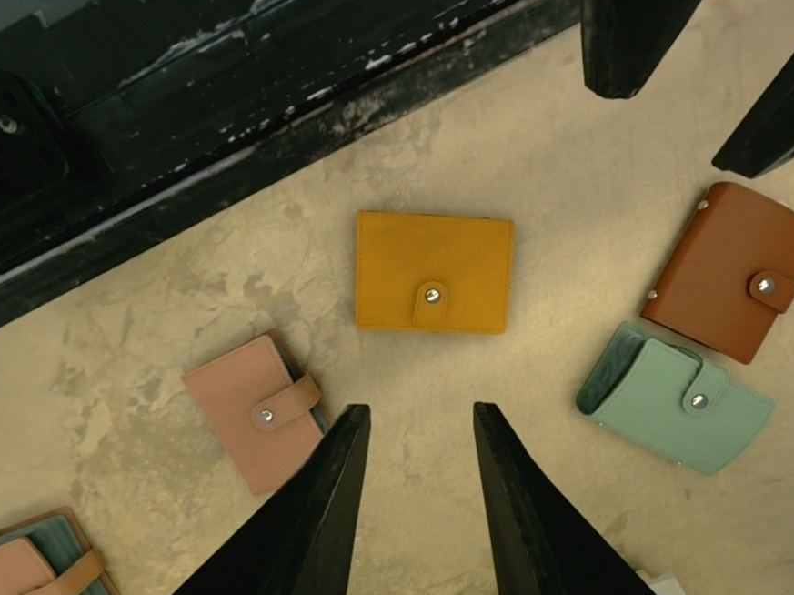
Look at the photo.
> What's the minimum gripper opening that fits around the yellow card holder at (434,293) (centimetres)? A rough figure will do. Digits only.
10
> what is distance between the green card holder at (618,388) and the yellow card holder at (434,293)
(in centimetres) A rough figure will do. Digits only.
14
